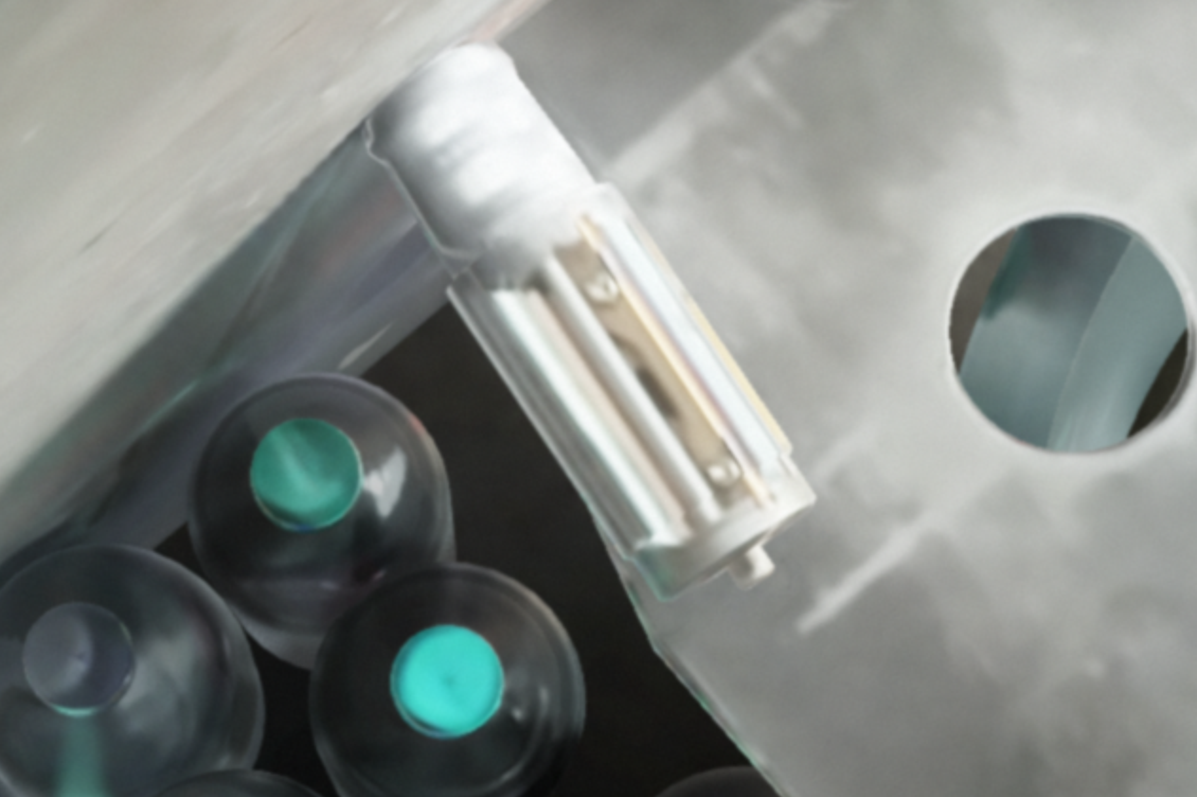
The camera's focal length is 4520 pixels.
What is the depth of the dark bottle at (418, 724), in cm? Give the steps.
Actual size ≈ 7.8 cm
Edge pixels: (327, 770), (573, 647)
Size in pixels = √((573 - 327)² + (770 - 647)²) = 275 px
Depth = focal length × actual size / size in pixels = 4520 × 7.8 / 275 = 128.2 cm
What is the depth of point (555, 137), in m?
1.114
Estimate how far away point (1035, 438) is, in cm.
122.0
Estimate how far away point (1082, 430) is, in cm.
128.6
